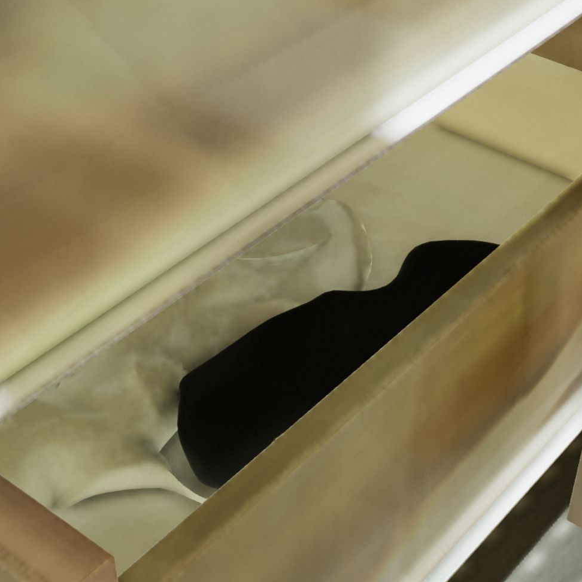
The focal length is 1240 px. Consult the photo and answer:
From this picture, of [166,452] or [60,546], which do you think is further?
[166,452]

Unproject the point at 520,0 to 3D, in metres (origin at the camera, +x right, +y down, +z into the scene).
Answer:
(0.067, -0.085, 0.361)

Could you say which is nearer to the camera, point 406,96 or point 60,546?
point 60,546

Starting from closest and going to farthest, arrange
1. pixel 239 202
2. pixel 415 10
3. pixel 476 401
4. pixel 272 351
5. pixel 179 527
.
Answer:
1. pixel 239 202
2. pixel 415 10
3. pixel 179 527
4. pixel 476 401
5. pixel 272 351

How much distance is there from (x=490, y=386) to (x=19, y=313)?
277 mm

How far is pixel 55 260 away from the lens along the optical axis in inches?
9.61

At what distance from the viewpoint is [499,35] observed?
36.0 cm

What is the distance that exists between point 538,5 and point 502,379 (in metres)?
0.17

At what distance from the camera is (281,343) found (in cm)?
55.9

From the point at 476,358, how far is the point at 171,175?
223 mm

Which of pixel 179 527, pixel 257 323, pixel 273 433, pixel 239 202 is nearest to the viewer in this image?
pixel 239 202

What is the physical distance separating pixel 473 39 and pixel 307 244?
31.8 cm

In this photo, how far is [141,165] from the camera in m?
0.25

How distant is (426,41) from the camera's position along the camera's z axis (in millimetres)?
327

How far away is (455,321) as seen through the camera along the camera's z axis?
0.43 meters

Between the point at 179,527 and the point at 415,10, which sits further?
the point at 179,527

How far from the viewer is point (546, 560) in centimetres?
60.5

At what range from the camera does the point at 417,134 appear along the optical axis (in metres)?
0.78

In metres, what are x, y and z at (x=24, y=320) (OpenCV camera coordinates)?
(-0.052, 0.006, 0.244)

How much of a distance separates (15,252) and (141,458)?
0.32m

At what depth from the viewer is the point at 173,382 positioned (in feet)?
1.86

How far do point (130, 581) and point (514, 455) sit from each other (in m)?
0.25

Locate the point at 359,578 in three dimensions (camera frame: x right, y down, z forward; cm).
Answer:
(2.5, 10.6, 45.7)
